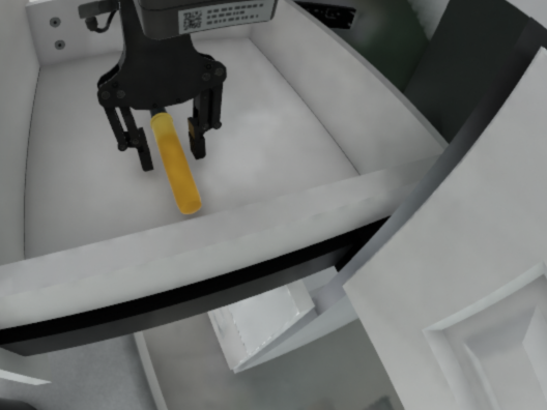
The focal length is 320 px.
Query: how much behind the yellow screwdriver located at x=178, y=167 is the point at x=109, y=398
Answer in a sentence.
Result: Measured from the camera, the point at x=109, y=398 sits behind the yellow screwdriver located at x=178, y=167 by 0.120 metres.
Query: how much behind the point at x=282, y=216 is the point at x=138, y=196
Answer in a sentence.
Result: Measured from the camera, the point at x=138, y=196 sits behind the point at x=282, y=216 by 0.089 metres.
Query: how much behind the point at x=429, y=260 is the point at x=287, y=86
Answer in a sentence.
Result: Measured from the camera, the point at x=287, y=86 sits behind the point at x=429, y=260 by 0.244 metres.
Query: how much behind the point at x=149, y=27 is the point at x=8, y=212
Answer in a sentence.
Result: Measured from the camera, the point at x=8, y=212 sits behind the point at x=149, y=27 by 0.089 metres.
